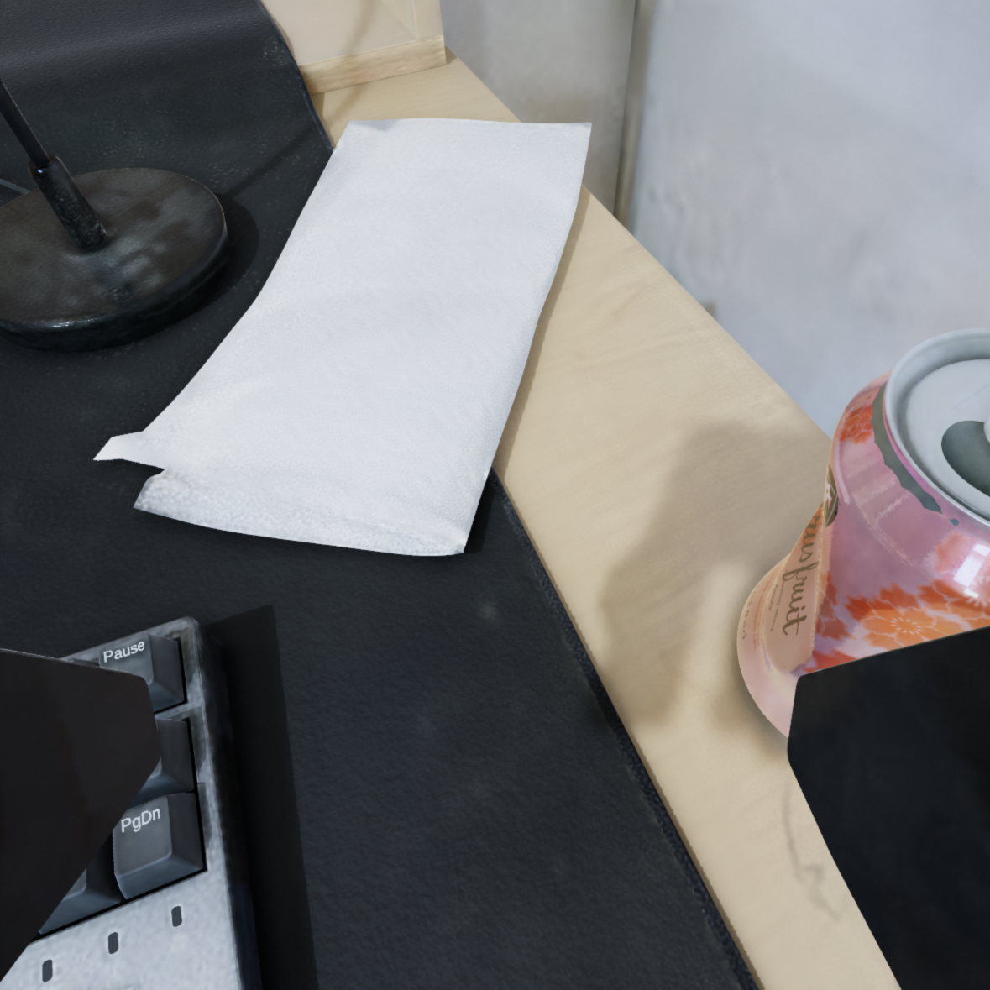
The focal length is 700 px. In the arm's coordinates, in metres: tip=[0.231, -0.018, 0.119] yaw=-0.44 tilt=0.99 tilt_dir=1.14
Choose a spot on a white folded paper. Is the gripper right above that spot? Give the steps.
White folded paper: at (469, 252)
Where the gripper would land: (512, 869)
Gap right in the picture: about -0.028 m
Gap up in the picture: about 0.265 m
Picture right, in the arm's axes = (cos(yaw), sin(yaw)) = (cos(-0.44), sin(-0.44)) = (0.905, -0.426)
Picture up, in the arm's axes = (-sin(yaw), cos(yaw)) = (0.426, 0.905)
Move = gap right * picture right + gap up * picture up = -0.028 * (0.905, -0.426) + 0.265 * (0.426, 0.905) = (0.088, 0.252) m
Target = tip + move = (0.231, -0.018) + (0.088, 0.252) = (0.319, 0.234) m
Distance to move = sqrt(0.088^2 + 0.252^2) = 0.267 m
Lined up (within 0.02 m)? 0.267 >= 0.02, so no
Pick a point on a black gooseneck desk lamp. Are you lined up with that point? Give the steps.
Black gooseneck desk lamp: at (70, 293)
Where the gripper would land: (512, 869)
Gap right in the picture: about -0.201 m
Gap up in the picture: about 0.217 m
Picture right, in the arm's axes = (cos(yaw), sin(yaw)) = (cos(-0.44), sin(-0.44)) = (0.905, -0.426)
Picture up, in the arm's axes = (-sin(yaw), cos(yaw)) = (0.426, 0.905)
Move = gap right * picture right + gap up * picture up = -0.201 * (0.905, -0.426) + 0.217 * (0.426, 0.905) = (-0.089, 0.282) m
Target = tip + move = (0.231, -0.018) + (-0.089, 0.282) = (0.142, 0.264) m
Distance to move = sqrt((-0.089)^2 + 0.282^2) = 0.296 m
Lined up (within 0.02 m)? 0.296 >= 0.02, so no
